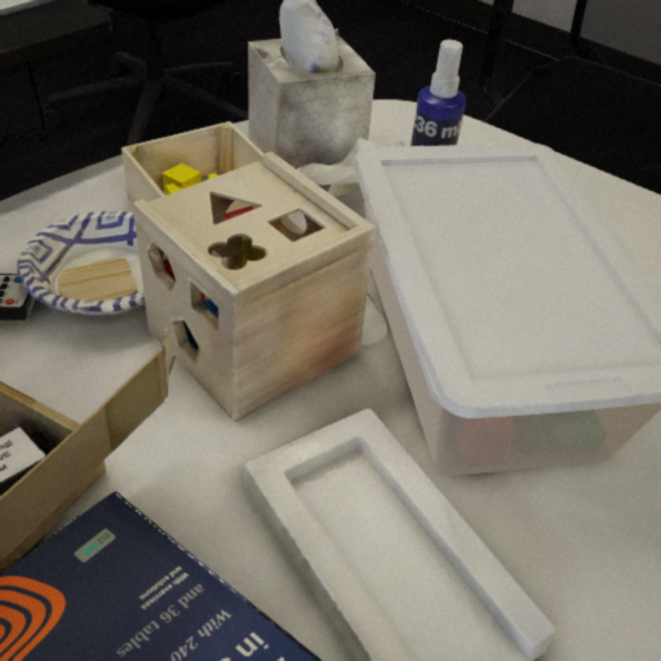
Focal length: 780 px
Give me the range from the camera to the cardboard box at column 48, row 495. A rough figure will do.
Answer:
Close to 40 centimetres.
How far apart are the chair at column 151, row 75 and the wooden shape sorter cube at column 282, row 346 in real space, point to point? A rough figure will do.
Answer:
About 202 centimetres.
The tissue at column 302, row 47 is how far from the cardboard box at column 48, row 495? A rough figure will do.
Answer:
approx 58 centimetres
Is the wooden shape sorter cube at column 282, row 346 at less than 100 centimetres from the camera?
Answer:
yep
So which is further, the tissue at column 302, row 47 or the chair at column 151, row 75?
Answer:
That would be the chair.
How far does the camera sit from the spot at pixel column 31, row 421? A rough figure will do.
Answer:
I'd estimate 59 centimetres.
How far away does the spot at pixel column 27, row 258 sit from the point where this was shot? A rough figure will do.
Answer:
About 72 centimetres from the camera.
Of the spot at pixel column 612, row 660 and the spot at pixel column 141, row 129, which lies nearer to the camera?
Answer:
The spot at pixel column 612, row 660, by the look of it.
